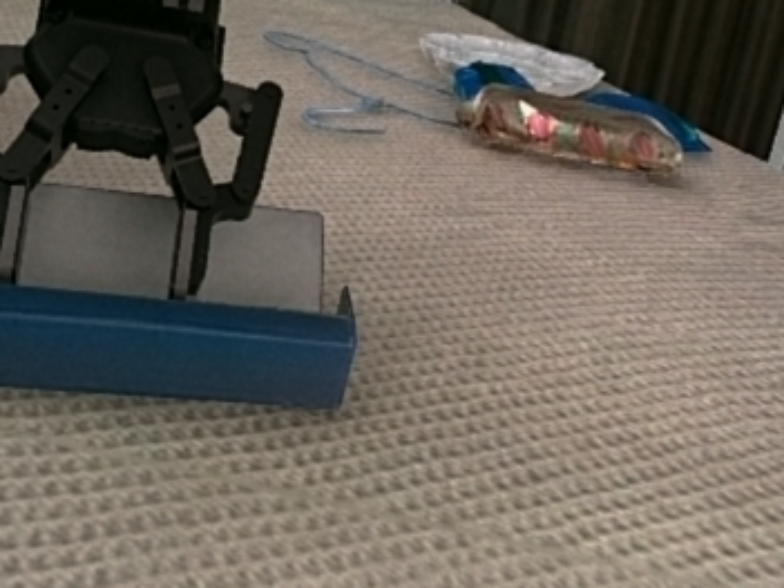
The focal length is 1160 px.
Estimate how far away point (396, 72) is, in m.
1.00
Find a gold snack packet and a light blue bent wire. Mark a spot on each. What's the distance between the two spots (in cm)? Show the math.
Gold snack packet: pixel (488, 110), depth ≈ 85.5 cm
Light blue bent wire: pixel (376, 103), depth ≈ 89.4 cm
Gap in the image plane ≈ 8.6 cm
Depth gap = 89.4 - 85.5 = 3.9 cm
Distance = √(gap in the image plane² + depth gap²) = √(8.6² + 3.9²) = 9.4 cm
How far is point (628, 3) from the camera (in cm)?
154.1
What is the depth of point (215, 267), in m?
0.54
